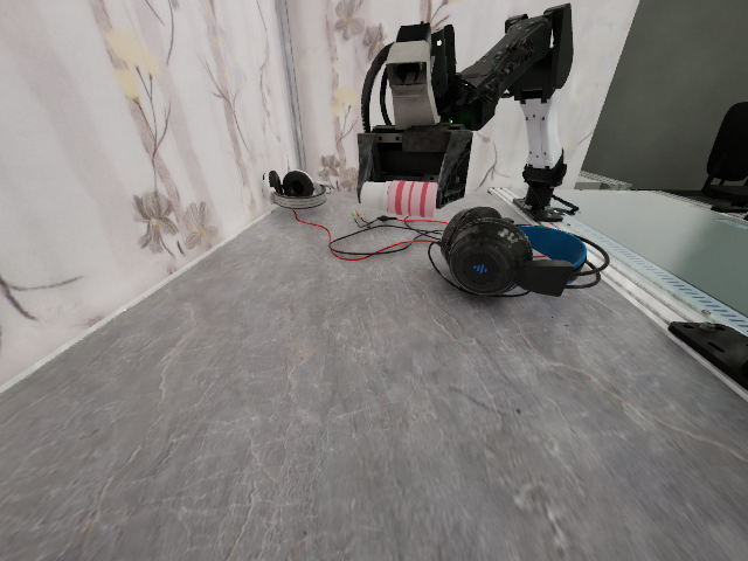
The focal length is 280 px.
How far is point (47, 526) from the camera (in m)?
0.180
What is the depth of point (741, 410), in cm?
25.0
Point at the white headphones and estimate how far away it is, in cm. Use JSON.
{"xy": [299, 186], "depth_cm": 86.9}
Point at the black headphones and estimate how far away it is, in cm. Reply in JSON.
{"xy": [484, 253], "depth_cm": 35.7}
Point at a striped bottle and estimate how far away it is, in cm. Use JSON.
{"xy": [372, 195], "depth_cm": 26.4}
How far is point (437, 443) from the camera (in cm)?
22.5
